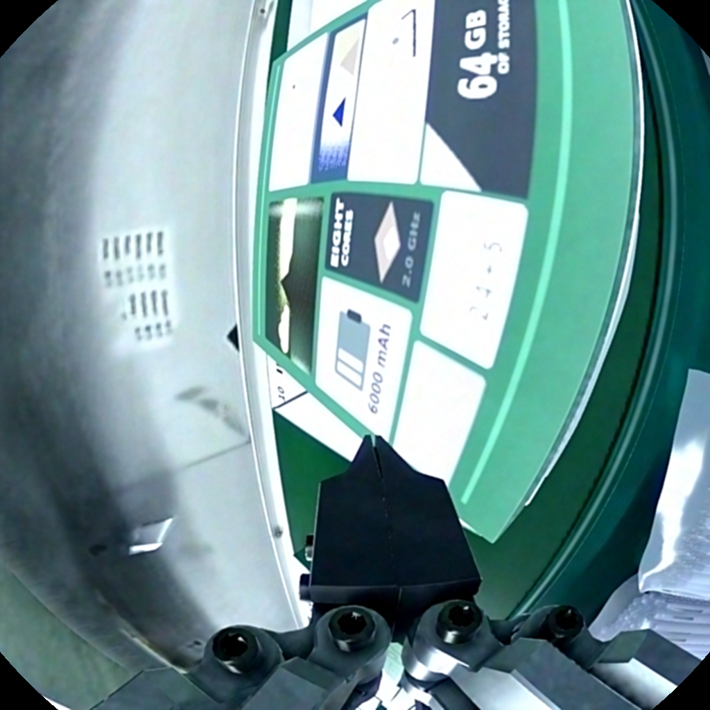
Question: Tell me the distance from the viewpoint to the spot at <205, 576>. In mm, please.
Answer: About 456 mm

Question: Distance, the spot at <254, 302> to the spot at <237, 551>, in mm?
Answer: About 498 mm

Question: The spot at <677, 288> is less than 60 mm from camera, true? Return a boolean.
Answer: False

